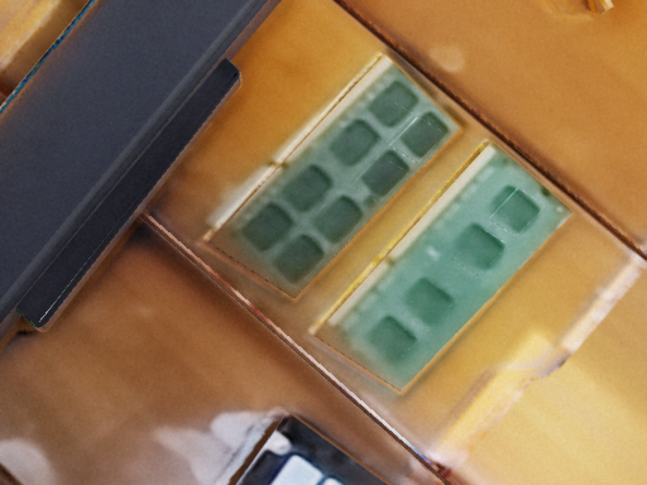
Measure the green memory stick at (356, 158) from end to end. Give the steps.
Real span ≈ 6.8 cm
Opposite edges: (249, 270), (421, 92)
Span in the image = √((421 - 249)² + (270 - 92)²) = 248 px
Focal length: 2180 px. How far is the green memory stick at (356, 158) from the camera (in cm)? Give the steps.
Distance = focal length · real span / span in the image = 2180 · 6.8 / 248 = 59.8 cm
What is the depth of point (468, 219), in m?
0.59
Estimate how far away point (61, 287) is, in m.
0.58
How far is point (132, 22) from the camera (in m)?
0.58
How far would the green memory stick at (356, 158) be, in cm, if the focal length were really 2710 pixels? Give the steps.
Distance = focal length · real span / span in the image = 2710 · 6.8 / 248 = 74.3 cm
